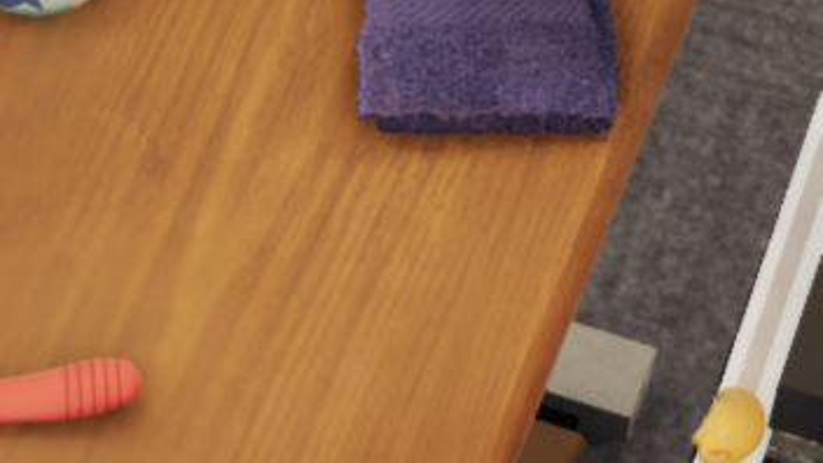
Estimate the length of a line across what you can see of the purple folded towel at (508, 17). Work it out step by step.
True span ≈ 10.0 cm
Endpoints: (364, 20), (612, 16)
Span in pixels = √((612 - 364)² + (20 - 16)²) = 248 px
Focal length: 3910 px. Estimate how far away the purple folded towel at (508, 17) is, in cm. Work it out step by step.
Depth = focal length · true span / span in pixels = 3910 · 10.0 / 248 = 157.7 cm
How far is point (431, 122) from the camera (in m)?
1.543
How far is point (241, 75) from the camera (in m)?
1.565
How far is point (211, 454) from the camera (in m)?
1.464
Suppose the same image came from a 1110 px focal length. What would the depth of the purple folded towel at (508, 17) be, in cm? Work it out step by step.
Depth = focal length · true span / span in pixels = 1110 · 10.0 / 248 = 44.8 cm
